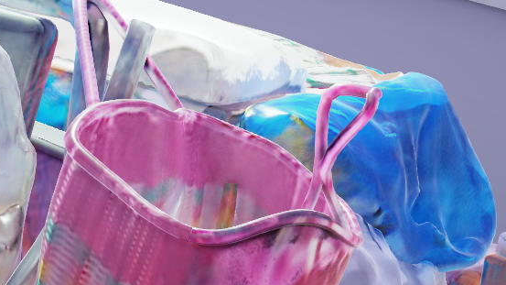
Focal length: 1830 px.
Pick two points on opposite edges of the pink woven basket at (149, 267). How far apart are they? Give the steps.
Real size ≈ 32.5 cm
Edge pixels: (48, 212), (352, 252)
Apparent size = √((352 − 48)² + (252 − 212)²) = 307 px
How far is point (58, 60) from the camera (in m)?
2.187
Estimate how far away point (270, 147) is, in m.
2.029
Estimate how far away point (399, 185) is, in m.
2.250
